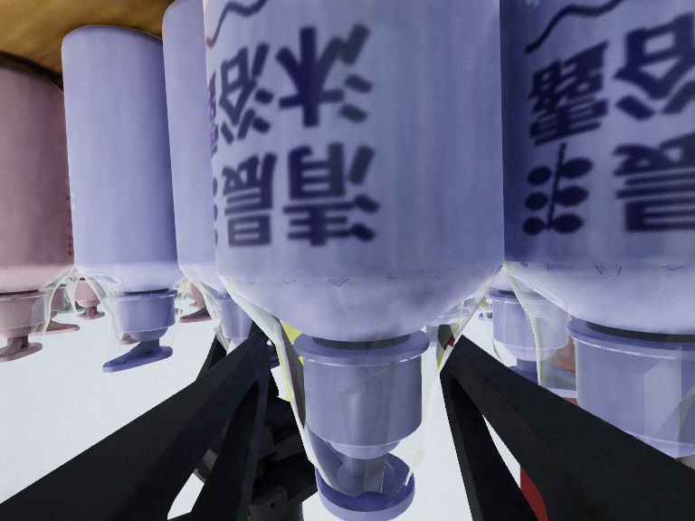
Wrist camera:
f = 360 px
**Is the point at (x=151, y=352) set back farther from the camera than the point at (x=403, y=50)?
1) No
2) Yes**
2)

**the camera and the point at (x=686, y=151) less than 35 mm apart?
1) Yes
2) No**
2)

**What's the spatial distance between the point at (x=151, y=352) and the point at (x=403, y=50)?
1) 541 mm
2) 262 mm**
2)

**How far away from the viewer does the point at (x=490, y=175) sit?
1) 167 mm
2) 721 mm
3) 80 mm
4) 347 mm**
3)

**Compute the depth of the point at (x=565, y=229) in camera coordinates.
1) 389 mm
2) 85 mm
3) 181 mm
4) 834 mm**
2)

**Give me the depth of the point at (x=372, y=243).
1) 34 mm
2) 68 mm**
2)

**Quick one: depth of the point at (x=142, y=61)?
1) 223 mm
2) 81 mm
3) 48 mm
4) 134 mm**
1)

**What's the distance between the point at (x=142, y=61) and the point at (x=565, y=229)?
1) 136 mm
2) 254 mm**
2)

